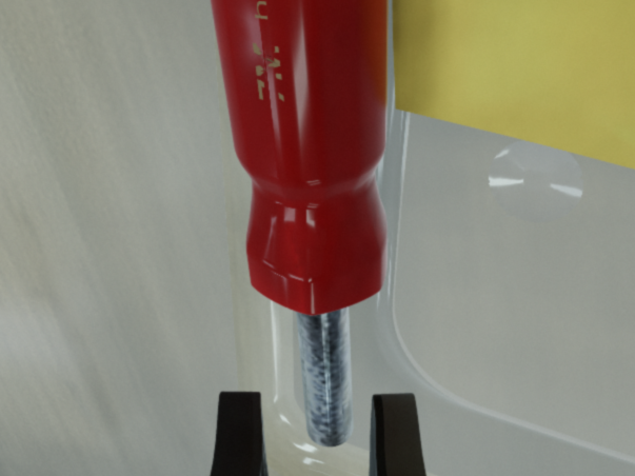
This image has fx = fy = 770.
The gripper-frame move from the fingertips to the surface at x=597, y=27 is 4.1 cm to the right, 6.9 cm up and 1.1 cm forward.
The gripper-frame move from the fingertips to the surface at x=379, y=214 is 1.2 cm to the right, 3.0 cm up and 2.6 cm forward.
